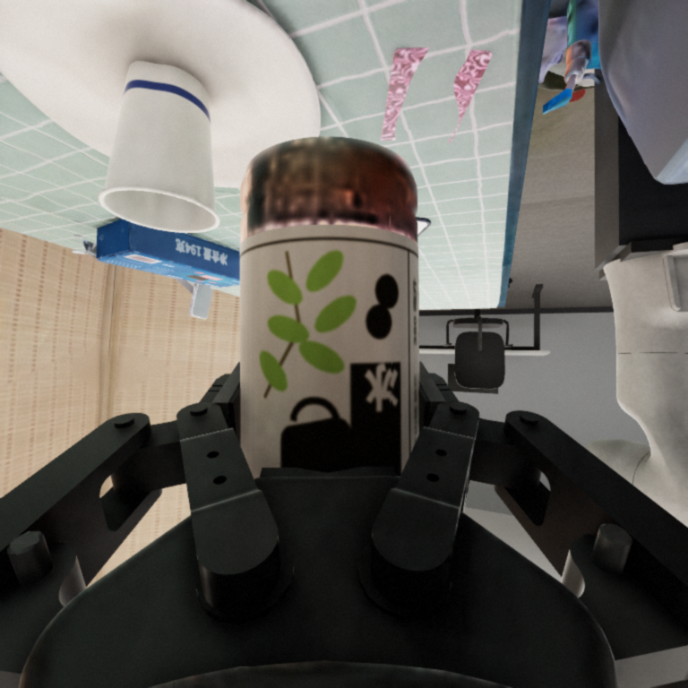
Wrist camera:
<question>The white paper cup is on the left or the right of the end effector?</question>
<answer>Left</answer>
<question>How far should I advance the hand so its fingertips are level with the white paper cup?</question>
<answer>4.3 in</answer>
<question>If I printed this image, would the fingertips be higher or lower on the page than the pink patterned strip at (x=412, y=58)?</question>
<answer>Lower</answer>
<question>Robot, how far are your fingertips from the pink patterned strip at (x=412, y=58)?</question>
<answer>7.8 in</answer>
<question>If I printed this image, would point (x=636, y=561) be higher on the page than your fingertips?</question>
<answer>No</answer>
